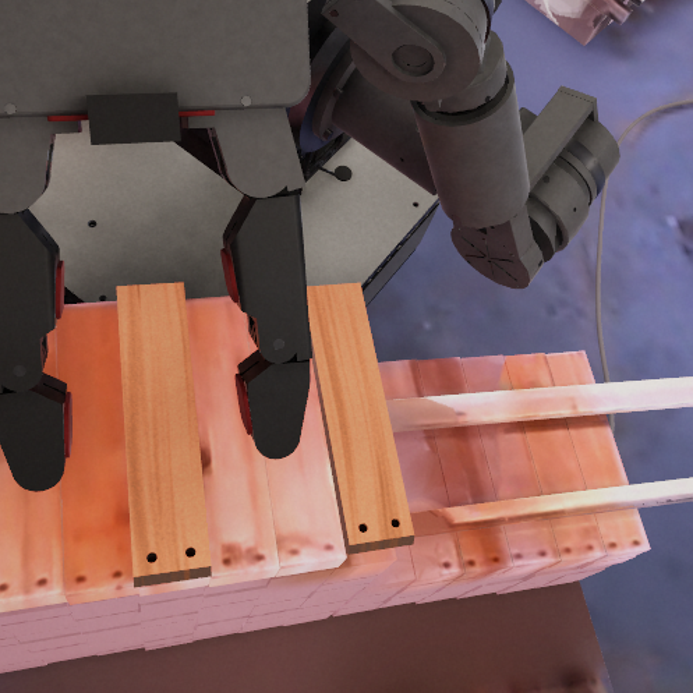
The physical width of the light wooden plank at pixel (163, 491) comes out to 4.1 centimetres.
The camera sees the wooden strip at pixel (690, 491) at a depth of 73.8 centimetres.
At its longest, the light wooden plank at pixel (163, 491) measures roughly 18.3 centimetres.
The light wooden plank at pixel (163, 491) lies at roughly 49.1 centimetres from the camera.
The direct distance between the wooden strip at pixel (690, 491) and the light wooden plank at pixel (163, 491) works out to 47.1 centimetres.
